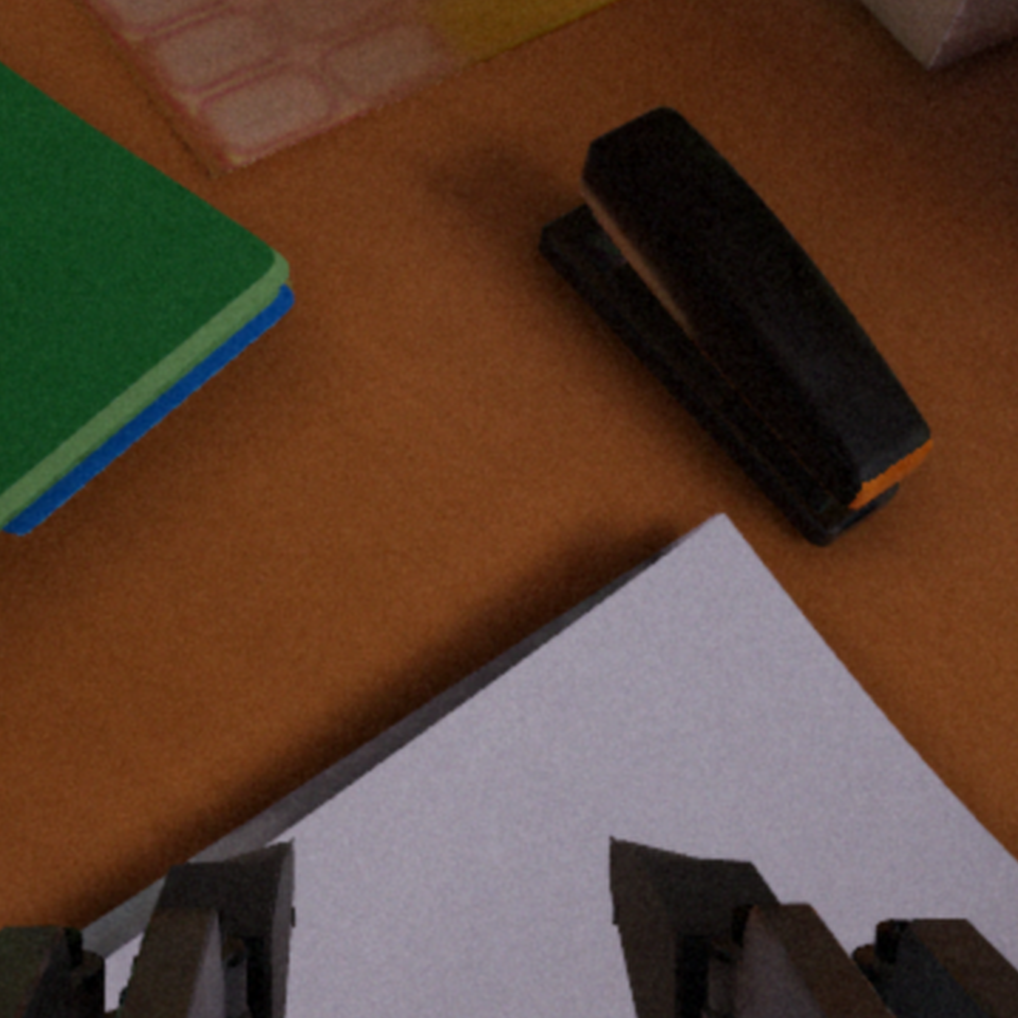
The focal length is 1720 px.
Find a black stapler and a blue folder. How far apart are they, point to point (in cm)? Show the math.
Black stapler: pixel (679, 262), depth ≈ 44.7 cm
Blue folder: pixel (270, 310), depth ≈ 44.1 cm
Difference in the image plane ≈ 10.6 cm
Depth difference = 44.7 - 44.1 = 0.6 cm
Straight-line distance = √(difference in the image plane² + depth difference²) = √(10.6² + 0.6²) = 10.6 cm
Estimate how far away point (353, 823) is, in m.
0.380
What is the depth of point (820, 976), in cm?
13.5
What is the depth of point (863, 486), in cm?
43.5
